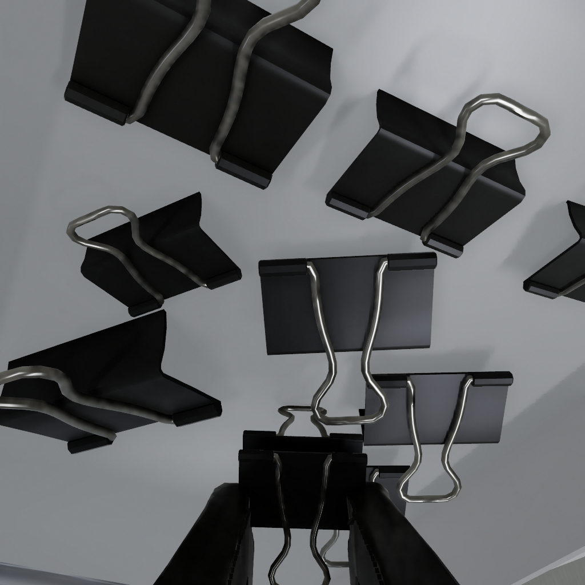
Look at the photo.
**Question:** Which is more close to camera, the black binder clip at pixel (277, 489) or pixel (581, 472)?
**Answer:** black binder clip at pixel (277, 489)

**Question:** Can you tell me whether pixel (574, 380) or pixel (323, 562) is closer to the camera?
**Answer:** pixel (323, 562)

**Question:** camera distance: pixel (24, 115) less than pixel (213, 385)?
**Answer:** yes

